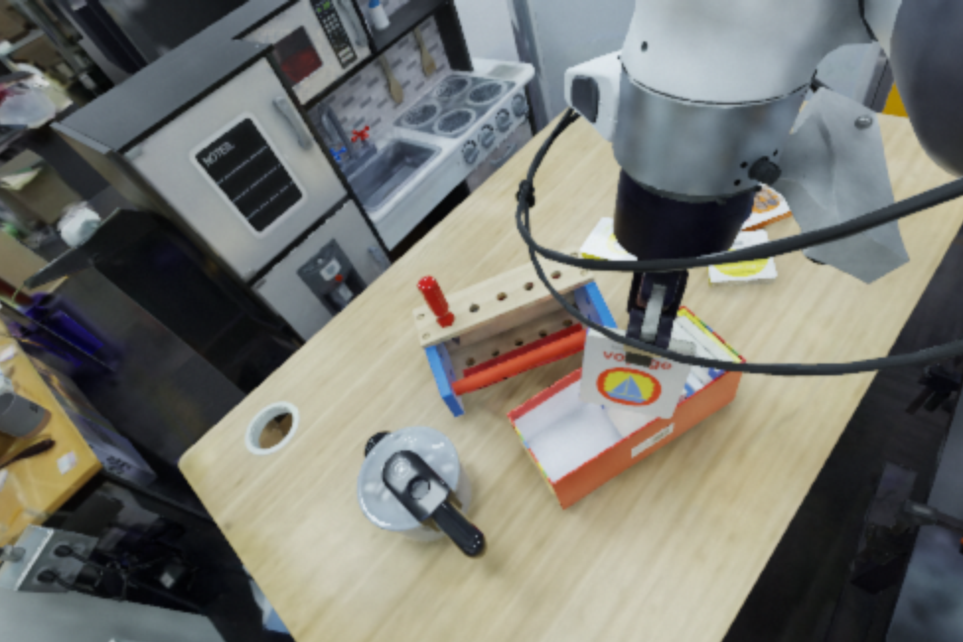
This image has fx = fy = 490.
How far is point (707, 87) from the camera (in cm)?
20.4
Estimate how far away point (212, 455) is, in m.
0.784
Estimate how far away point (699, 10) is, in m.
0.188
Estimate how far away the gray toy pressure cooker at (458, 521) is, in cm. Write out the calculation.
Actual size: about 6.7 cm
Edge pixels: (439, 505), (487, 545)
Apparent size = sqrt((487 - 439)^2 + (545 - 505)^2) = 62 px
Depth = focal length * actual size / apparent size = 490 * 6.7 / 62 = 53.0 cm
